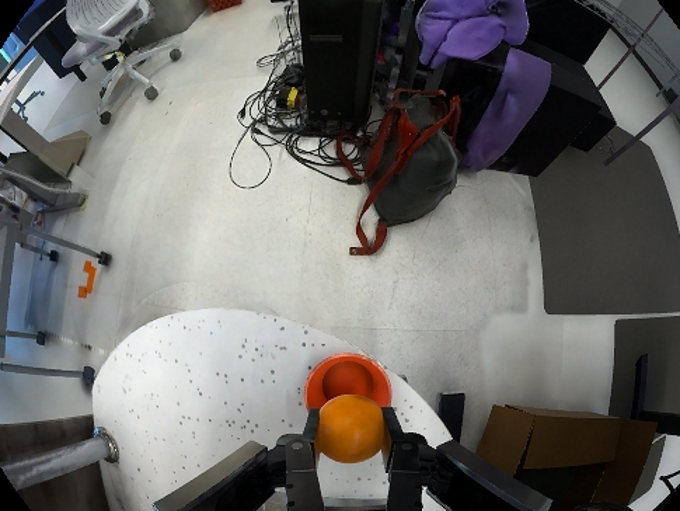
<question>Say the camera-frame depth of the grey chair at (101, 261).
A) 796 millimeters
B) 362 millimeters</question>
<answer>A</answer>
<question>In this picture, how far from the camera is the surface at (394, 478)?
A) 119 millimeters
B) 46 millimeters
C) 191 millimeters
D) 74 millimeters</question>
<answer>D</answer>
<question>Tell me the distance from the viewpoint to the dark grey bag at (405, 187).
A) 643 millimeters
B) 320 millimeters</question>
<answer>A</answer>
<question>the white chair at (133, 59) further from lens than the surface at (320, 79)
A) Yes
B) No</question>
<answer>A</answer>
